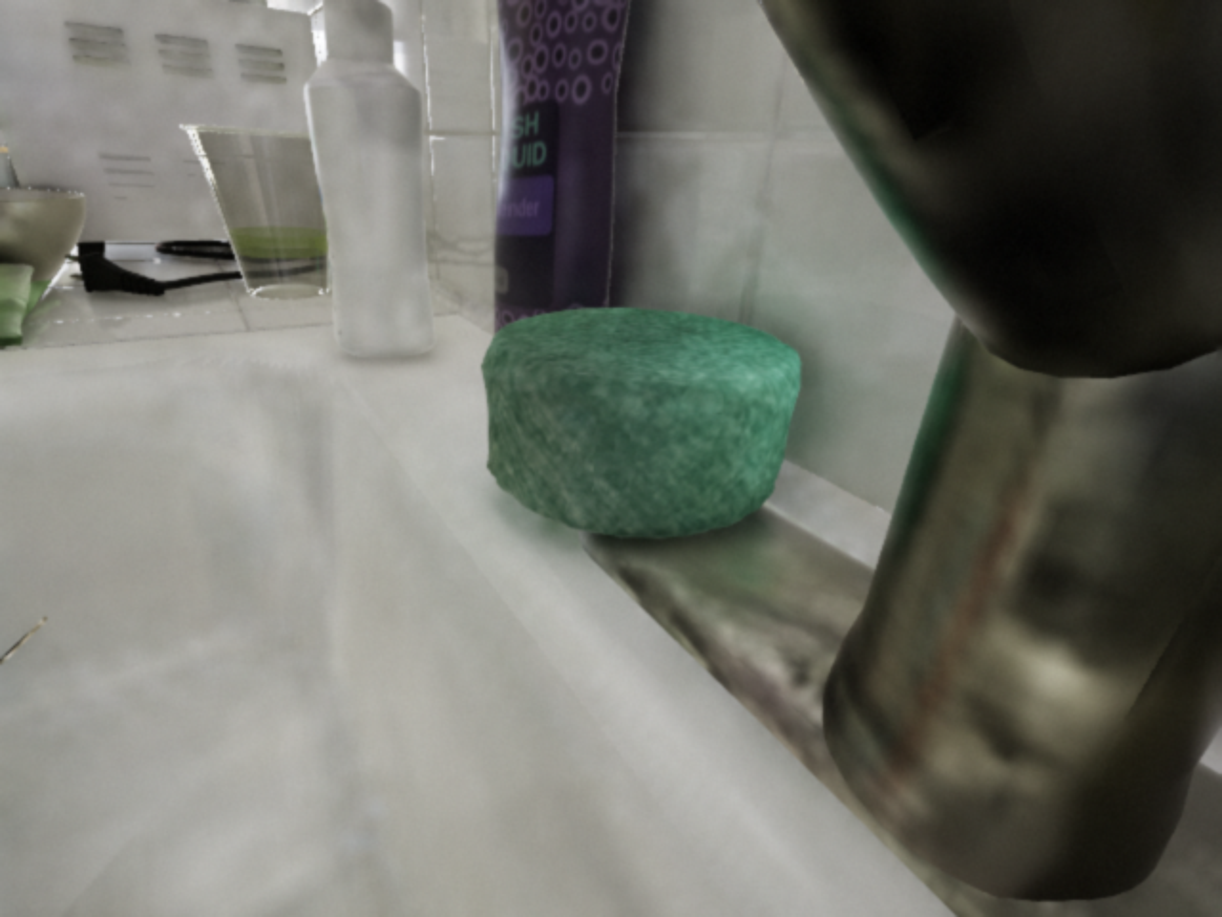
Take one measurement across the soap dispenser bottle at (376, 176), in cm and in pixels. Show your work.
Real span: about 5.1 cm
Edge pixels: (318, 184), (423, 170)
Span in pixels = sqrt((423 - 318)^2 + (184 - 170)^2) = 106 px
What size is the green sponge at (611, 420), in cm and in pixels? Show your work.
Real span: about 8.8 cm
Edge pixels: (489, 412), (788, 433)
Span in pixels = sqrt((788 - 489)^2 + (433 - 412)^2) = 300 px
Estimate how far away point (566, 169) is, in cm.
23.9
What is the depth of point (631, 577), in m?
0.17
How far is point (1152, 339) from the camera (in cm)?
6.0
